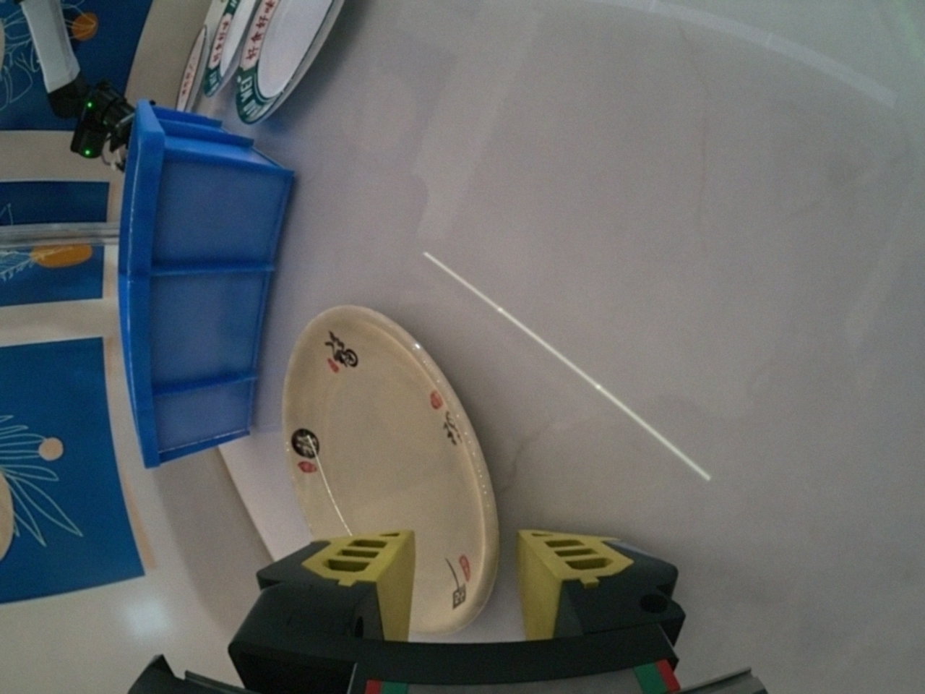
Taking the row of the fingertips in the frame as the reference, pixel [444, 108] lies above it.
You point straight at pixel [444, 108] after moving 0.8 centimetres left and 16.0 centimetres up.
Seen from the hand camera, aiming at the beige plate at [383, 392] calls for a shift up.
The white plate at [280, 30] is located 36.4 centimetres from the end effector's fingertips.
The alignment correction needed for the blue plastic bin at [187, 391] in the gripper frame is 19.2 centimetres left and 2.4 centimetres up.
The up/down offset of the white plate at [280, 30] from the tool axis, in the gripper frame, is 30.2 centimetres up.
